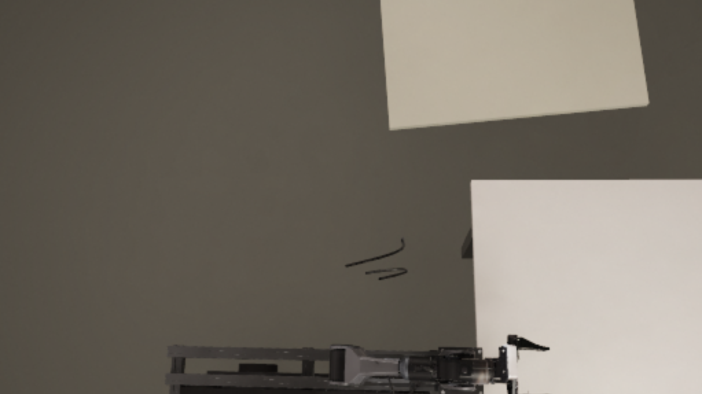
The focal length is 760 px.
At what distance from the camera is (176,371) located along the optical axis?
205.1 centimetres

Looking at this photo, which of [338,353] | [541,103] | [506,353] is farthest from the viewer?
[541,103]

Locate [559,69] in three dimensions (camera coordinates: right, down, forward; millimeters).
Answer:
(575, -352, 2122)

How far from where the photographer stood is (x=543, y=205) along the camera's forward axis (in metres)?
2.040

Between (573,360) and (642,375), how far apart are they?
0.169m

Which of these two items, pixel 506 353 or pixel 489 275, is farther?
pixel 489 275

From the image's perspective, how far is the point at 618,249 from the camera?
6.566ft

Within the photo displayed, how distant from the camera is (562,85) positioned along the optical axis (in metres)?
2.111

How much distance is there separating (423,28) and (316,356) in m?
0.966

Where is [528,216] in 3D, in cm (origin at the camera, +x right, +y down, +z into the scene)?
(47.0, 5.1, 203.6)

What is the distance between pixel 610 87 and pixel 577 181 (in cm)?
28.4

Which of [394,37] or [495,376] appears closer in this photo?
[495,376]

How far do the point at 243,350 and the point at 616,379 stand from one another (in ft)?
3.136

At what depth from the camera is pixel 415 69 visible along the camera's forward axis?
7.059 feet

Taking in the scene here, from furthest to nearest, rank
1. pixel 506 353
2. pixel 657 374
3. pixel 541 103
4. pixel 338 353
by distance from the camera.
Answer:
pixel 541 103
pixel 657 374
pixel 338 353
pixel 506 353

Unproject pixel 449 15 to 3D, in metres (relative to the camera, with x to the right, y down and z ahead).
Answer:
(0.281, -0.516, 2.180)

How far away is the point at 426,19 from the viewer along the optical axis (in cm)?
218.2

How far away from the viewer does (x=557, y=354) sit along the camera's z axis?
1.953 meters

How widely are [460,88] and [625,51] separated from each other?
459 millimetres

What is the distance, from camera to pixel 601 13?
2.150m

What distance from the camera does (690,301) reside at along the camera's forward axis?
6.432ft

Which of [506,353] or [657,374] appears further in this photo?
[657,374]

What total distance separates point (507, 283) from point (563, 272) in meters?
0.147
